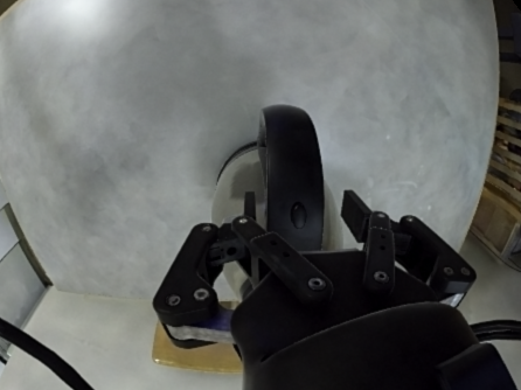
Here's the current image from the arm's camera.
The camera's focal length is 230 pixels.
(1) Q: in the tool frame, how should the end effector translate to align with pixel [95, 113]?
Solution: Move 29.0 centimetres left and 7.0 centimetres up to align with pixel [95, 113].
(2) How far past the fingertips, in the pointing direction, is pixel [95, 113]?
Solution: 17.9 centimetres in the pointing direction.
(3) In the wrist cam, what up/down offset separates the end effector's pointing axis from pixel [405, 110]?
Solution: Jog 7.7 centimetres up.
